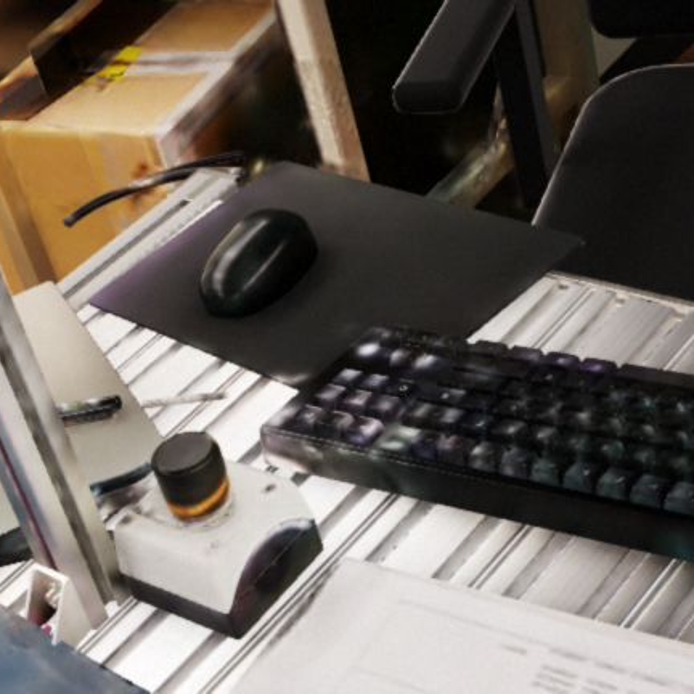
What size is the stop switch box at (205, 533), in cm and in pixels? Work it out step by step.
True size ≈ 9.1 cm
Endpoints: (139, 499), (295, 580)
Apparent size = sqrt((295 - 139)^2 + (580 - 499)^2) = 176 px
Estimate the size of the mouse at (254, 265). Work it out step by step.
True size ≈ 9.1 cm
Endpoints: (207, 313), (303, 216)
Apparent size = sqrt((303 - 207)^2 + (313 - 216)^2) = 136 px
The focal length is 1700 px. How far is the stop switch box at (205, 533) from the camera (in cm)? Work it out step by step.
Depth = focal length * true size / apparent size = 1700 * 9.1 / 176 = 87.9 cm
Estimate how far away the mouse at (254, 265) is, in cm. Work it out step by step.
Depth = focal length * true size / apparent size = 1700 * 9.1 / 136 = 113.8 cm
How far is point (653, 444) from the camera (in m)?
0.857
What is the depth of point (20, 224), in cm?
233.1
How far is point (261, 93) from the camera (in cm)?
231.4
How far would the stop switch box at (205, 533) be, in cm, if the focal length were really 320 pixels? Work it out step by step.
Depth = focal length * true size / apparent size = 320 * 9.1 / 176 = 16.5 cm
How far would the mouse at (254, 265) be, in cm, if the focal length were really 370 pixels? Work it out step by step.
Depth = focal length * true size / apparent size = 370 * 9.1 / 136 = 24.8 cm
